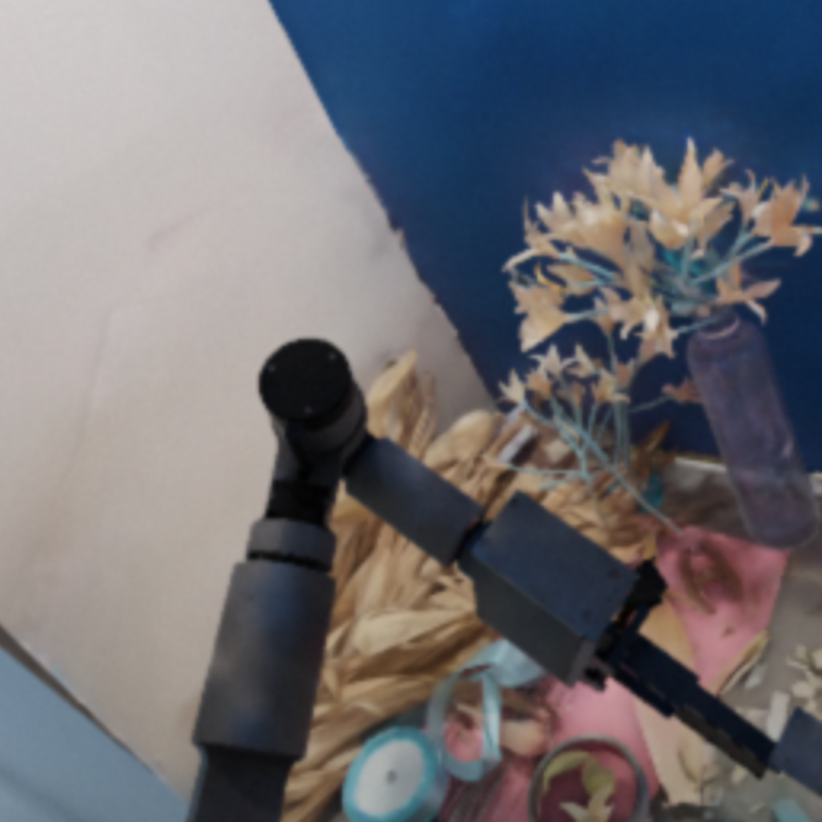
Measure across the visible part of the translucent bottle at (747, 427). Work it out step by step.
Physical span: about 6.0 cm
Edge pixels: (716, 438), (789, 414)
Span in the image = sqrt((789 - 716)^2 + (438 - 414)^2) = 77 px
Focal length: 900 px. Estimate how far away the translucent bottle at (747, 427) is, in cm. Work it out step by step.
Depth = focal length * physical span / span in the image = 900 * 6.0 / 77 = 70.1 cm
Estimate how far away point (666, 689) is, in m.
0.485
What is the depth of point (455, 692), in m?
0.748
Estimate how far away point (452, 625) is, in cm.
77.1
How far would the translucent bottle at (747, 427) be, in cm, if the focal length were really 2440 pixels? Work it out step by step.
Depth = focal length * physical span / span in the image = 2440 * 6.0 / 77 = 190.1 cm
